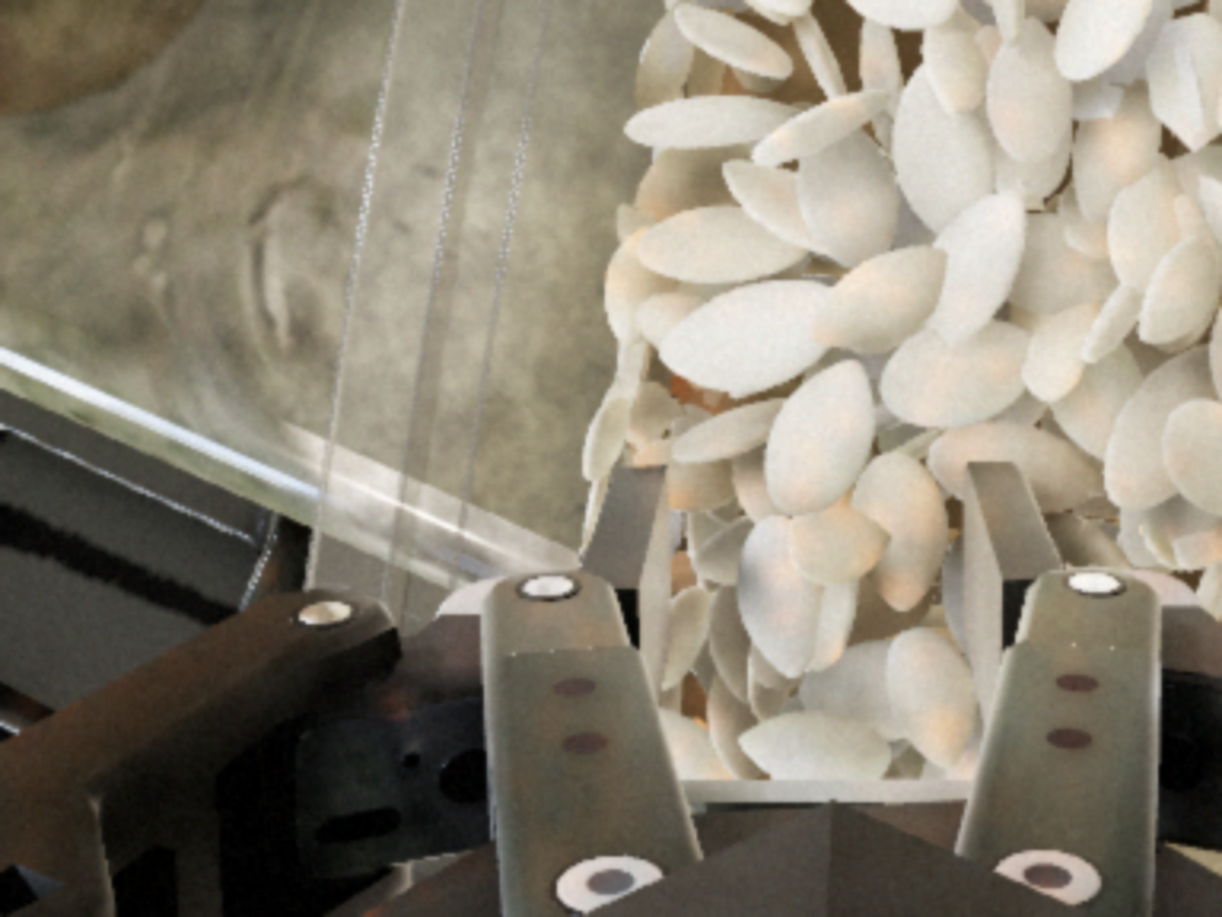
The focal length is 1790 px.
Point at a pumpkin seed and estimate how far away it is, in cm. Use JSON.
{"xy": [863, 307], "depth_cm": 19.9}
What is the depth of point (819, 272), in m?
0.220
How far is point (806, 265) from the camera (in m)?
0.213
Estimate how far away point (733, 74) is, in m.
0.221
